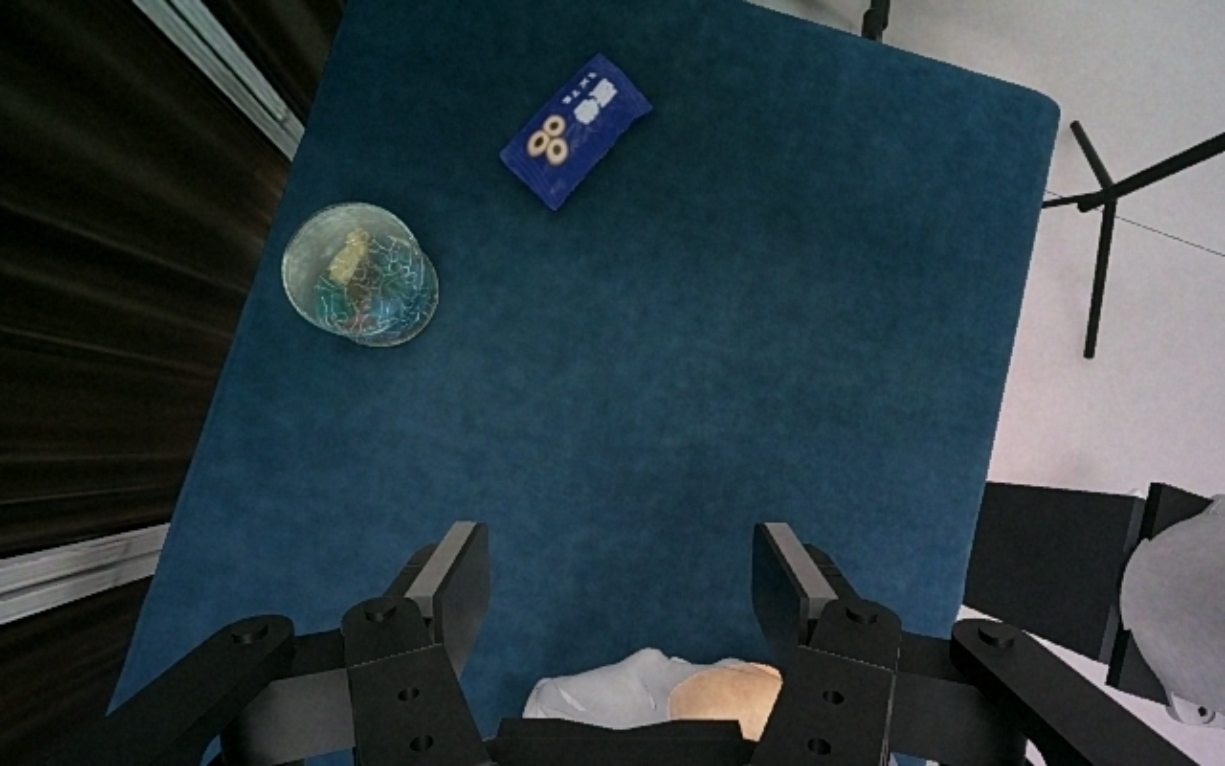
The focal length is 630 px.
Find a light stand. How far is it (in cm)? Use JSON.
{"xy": [1088, 200], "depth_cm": 108.9}
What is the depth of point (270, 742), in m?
0.096
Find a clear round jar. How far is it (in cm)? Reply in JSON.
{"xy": [422, 318], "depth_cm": 47.5}
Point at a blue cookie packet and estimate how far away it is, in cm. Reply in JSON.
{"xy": [550, 161], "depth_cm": 49.6}
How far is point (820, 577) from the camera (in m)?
0.117
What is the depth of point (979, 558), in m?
0.682
